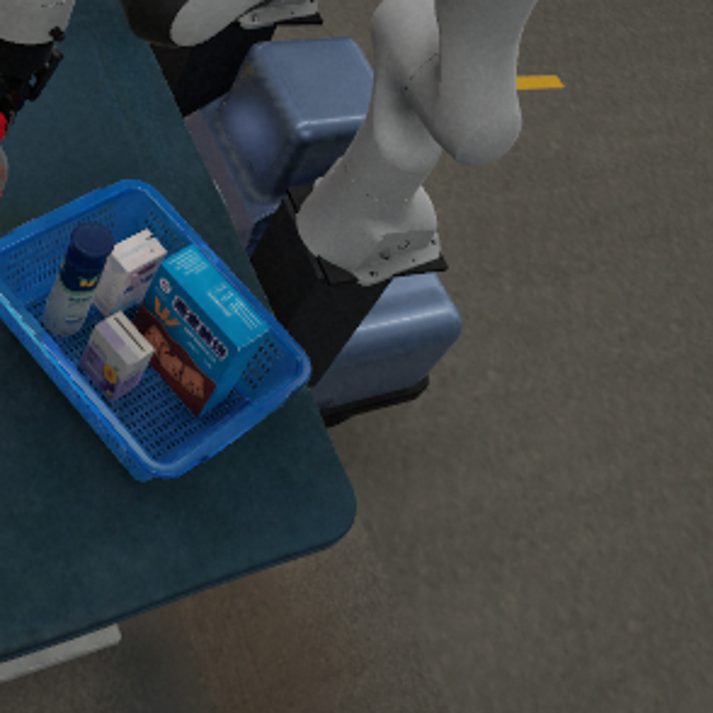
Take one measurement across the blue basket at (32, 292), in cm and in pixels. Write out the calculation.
Actual span: about 35.5 cm
Edge pixels: (49, 211), (237, 436)
Span in pixels = sqrt((237 - 49)^2 + (436 - 211)^2) = 293 px
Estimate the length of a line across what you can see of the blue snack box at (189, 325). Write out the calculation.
Actual span: about 15.4 cm
Edge pixels: (150, 282), (237, 378)
Span in pixels = sqrt((237 - 150)^2 + (378 - 282)^2) = 130 px
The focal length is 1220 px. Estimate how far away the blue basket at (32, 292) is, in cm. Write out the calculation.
Distance from the camera = focal length * actual span / span in pixels = 1220 * 35.5 / 293 = 147.8 cm
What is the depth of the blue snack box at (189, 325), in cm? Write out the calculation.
Distance from the camera = focal length * actual span / span in pixels = 1220 * 15.4 / 130 = 144.5 cm
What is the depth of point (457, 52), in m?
1.41
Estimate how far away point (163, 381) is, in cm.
150.3
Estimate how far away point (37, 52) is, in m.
1.06
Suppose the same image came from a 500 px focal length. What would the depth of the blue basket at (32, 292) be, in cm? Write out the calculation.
Distance from the camera = focal length * actual span / span in pixels = 500 * 35.5 / 293 = 60.6 cm
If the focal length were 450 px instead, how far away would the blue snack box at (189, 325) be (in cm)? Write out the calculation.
Distance from the camera = focal length * actual span / span in pixels = 450 * 15.4 / 130 = 53.3 cm
